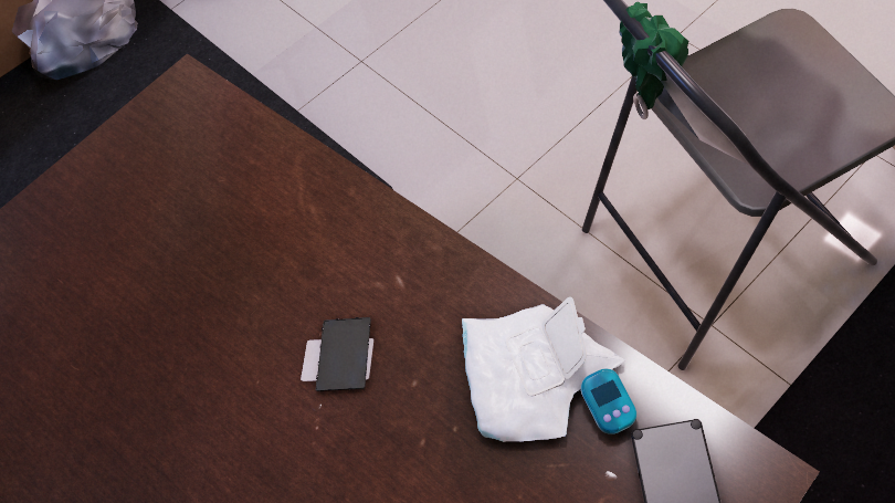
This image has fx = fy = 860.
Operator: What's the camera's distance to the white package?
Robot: It's about 1.022 meters away.
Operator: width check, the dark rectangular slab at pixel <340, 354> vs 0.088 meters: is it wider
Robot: Nope.
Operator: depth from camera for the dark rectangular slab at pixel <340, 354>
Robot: About 1.073 meters from the camera.
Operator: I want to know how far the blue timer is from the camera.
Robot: The blue timer sits about 0.990 meters away.
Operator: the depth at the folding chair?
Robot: Approximately 1.570 meters.
